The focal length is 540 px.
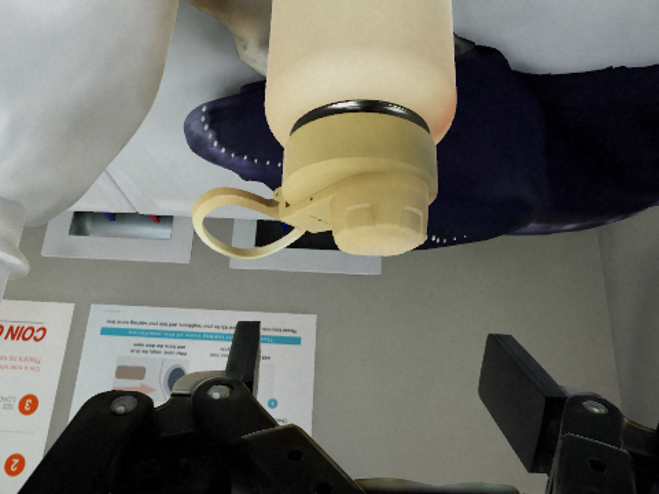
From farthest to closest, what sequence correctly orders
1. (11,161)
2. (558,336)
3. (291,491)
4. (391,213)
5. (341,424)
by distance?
(558,336) > (341,424) > (11,161) > (391,213) > (291,491)

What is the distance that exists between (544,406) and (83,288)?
3.171 ft

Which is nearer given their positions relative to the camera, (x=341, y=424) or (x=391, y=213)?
(x=391, y=213)

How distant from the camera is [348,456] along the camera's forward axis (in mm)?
873

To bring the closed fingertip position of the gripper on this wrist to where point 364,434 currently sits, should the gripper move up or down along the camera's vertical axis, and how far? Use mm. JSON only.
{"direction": "down", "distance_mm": 275}

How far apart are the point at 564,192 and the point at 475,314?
487 mm

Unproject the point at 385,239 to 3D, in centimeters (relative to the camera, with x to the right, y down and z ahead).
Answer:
(2.3, -0.3, 22.7)

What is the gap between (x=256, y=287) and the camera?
96.7cm

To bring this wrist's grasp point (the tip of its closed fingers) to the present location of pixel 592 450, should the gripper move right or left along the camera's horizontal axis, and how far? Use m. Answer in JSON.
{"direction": "right", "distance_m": 0.034}

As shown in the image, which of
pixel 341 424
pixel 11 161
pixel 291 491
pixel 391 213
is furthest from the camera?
pixel 341 424

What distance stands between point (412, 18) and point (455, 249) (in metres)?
0.81

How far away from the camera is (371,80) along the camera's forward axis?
0.22 m

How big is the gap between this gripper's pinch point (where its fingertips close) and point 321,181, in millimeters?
85

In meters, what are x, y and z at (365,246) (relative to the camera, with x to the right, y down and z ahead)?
(0.016, 0.000, 0.236)

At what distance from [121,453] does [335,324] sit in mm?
859

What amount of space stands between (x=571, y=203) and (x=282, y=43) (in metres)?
0.37

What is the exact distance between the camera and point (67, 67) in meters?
0.25

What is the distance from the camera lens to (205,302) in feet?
3.13

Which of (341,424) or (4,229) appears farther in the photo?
(341,424)

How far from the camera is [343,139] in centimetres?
21.7

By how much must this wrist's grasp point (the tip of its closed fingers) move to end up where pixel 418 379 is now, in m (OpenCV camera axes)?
(0.137, 0.193, 0.748)

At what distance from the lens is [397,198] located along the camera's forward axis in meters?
0.22

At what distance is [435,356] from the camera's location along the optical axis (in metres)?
0.93

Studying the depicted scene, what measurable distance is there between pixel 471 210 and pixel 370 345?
494mm

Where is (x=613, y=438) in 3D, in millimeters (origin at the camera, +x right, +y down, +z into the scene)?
(57, 38, 110)

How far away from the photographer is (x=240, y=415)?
0.10m

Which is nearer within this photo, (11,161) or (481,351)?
(11,161)
